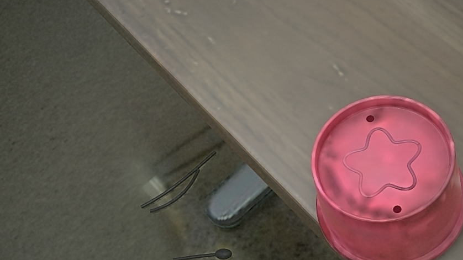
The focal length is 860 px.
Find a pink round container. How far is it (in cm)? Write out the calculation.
Position in the image: (382, 221)
Edges: (316, 201), (458, 166)
Size in the image = √((458 − 316)² + (201 − 166)²) = 146 px
Actual size ≈ 6.1 cm
Depth = focal length × actual size ÷ size in the image = 860 × 6.1 ÷ 146 = 35.9 cm
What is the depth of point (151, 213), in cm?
142.0
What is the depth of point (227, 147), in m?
1.448
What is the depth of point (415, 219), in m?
0.339
